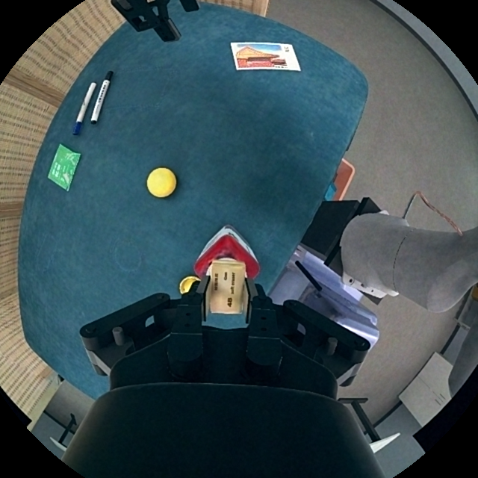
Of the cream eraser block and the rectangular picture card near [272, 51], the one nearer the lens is the cream eraser block.
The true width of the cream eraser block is 2.6 cm.
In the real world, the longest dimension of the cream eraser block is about 4.5 cm.
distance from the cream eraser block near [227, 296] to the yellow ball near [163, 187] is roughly 22.3 cm
